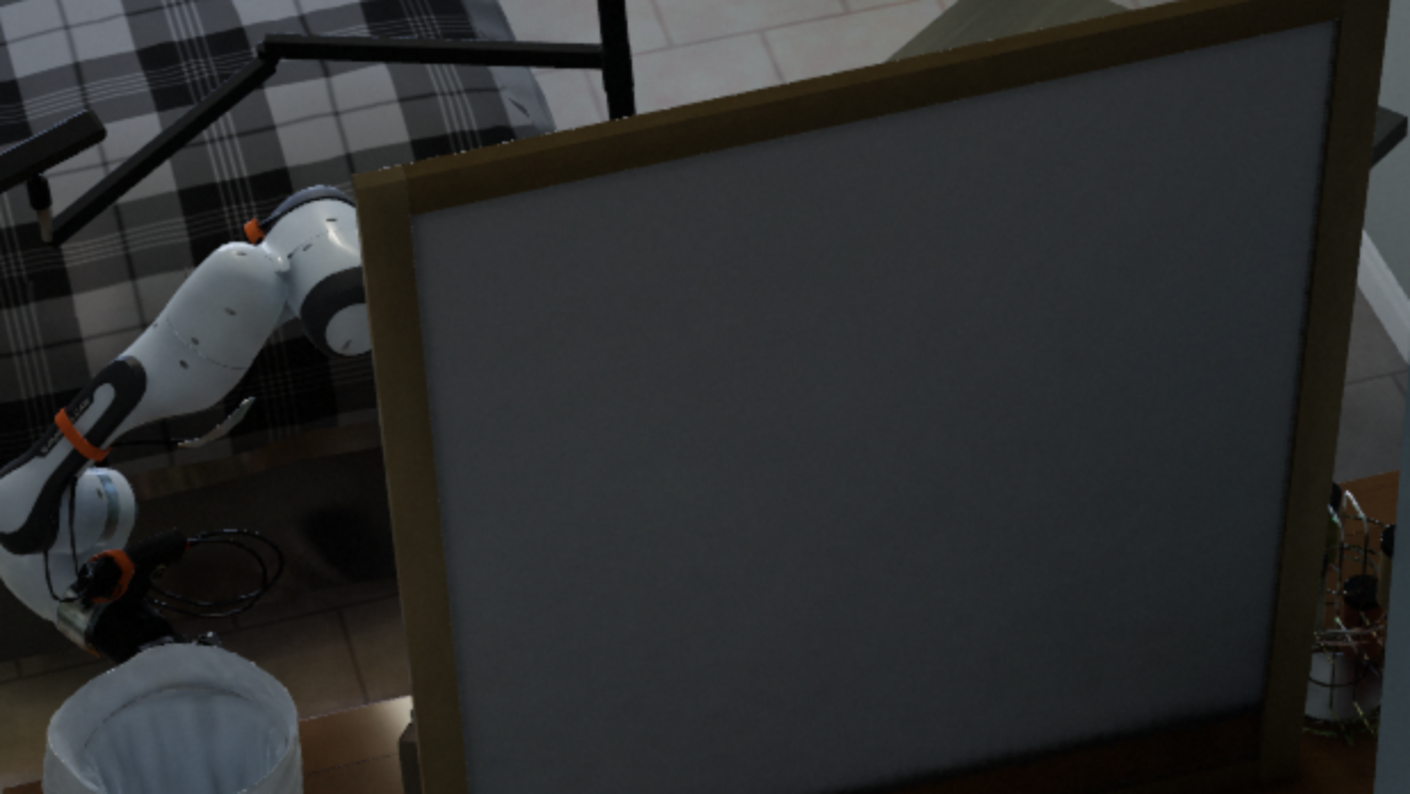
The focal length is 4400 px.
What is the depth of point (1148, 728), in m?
4.443
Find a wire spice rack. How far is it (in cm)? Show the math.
Location: (1342, 692)
Edge pixels: (1340, 734), (1361, 511)
Size in pixels = √((1361 − 1340)² + (734 − 511)²) = 224 px
Real size ≈ 23.2 cm
Distance = focal length × real size / size in pixels = 4400 × 23.2 / 224 = 455.7 cm
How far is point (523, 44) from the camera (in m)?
5.140
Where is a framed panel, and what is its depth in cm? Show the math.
Location: (781, 448)
Edge pixels: (397, 571), (1346, 371)
Size in pixels = √((1346 − 397)² + (571 − 371)²) = 970 px
Real size ≈ 90.6 cm
Distance = focal length × real size / size in pixels = 4400 × 90.6 / 970 = 411.0 cm
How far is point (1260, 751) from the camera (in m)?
4.502
